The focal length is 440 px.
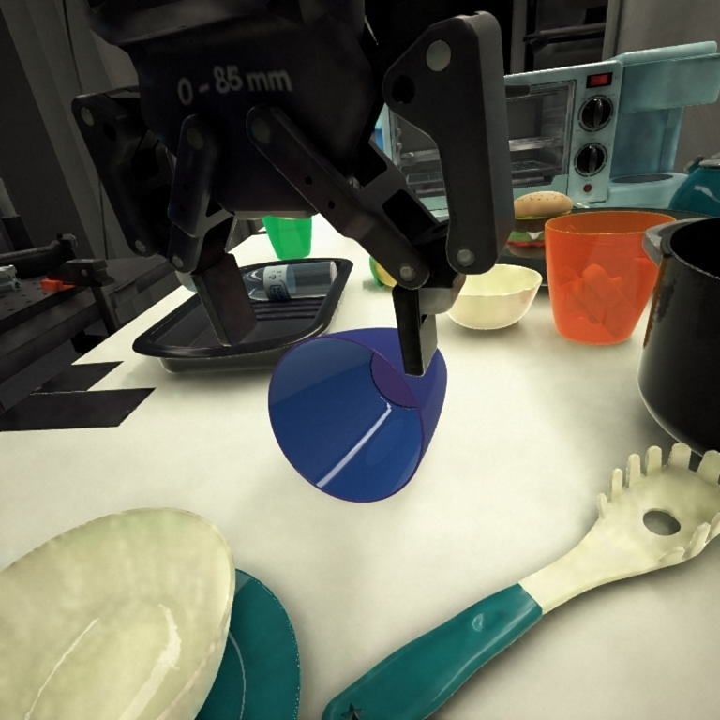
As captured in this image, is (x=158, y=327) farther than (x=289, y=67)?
Yes

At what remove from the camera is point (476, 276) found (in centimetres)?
39.0

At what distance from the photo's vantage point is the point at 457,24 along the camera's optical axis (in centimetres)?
9.3

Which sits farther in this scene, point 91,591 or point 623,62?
point 623,62

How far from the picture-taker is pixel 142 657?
14.5 cm

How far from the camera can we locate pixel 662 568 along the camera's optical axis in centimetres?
15.9

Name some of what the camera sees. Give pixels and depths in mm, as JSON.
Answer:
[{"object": "orange cup", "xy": [599, 261], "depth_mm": 276}, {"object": "blue cup", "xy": [319, 387], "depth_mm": 238}]

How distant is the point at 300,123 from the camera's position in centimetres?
12.3

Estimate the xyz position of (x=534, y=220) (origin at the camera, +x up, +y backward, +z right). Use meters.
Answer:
(0.151, -0.481, 0.189)

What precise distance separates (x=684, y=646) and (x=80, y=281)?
0.561 m

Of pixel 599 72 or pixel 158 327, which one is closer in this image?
pixel 158 327

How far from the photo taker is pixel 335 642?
148 millimetres

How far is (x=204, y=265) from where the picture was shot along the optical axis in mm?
184

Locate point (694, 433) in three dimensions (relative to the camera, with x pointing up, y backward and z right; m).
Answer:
(-0.031, -0.189, 0.143)

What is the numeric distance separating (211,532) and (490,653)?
0.307 feet

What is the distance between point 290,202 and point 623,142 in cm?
77.3

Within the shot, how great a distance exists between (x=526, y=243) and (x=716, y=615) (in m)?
0.411

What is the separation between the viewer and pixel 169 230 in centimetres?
18.2
